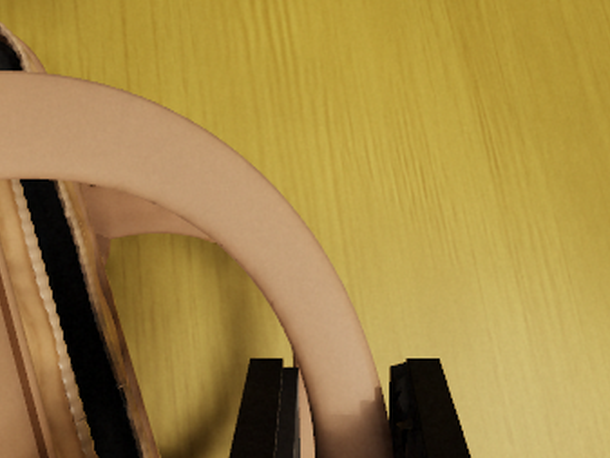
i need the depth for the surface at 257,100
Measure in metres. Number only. 0.289
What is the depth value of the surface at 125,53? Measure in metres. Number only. 0.278
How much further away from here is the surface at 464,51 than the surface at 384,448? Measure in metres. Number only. 0.215
